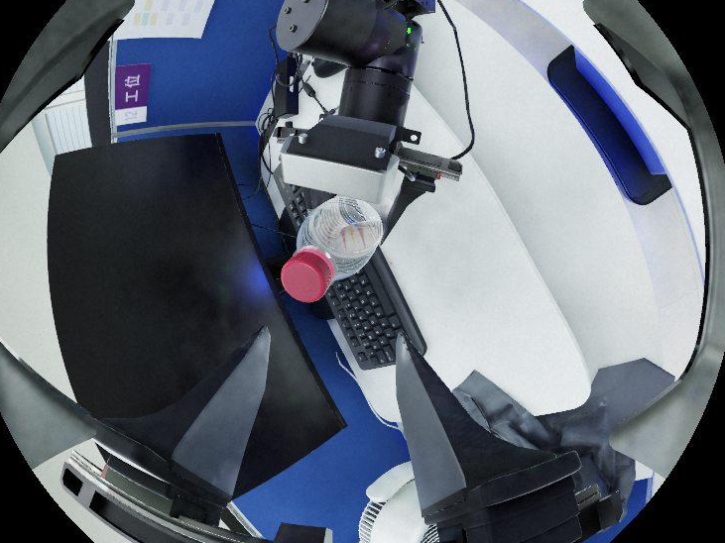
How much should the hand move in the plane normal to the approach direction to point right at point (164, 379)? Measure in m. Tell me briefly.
Move the gripper 0.235 metres left and 0.181 metres down.
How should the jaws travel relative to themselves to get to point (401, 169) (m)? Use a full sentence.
The move is 0.039 metres right, 0.053 metres up and 0.092 metres forward.
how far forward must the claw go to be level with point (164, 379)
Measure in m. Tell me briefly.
0.067 metres more.
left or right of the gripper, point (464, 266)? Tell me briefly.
From what I can see, right.
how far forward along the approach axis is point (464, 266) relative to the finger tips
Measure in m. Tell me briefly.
It's 0.200 metres.
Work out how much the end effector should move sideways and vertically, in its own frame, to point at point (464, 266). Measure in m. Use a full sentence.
It's 0.150 metres right and 0.083 metres down in the gripper's frame.
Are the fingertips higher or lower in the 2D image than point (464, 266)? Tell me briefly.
The fingertips are lower in the 2D image.
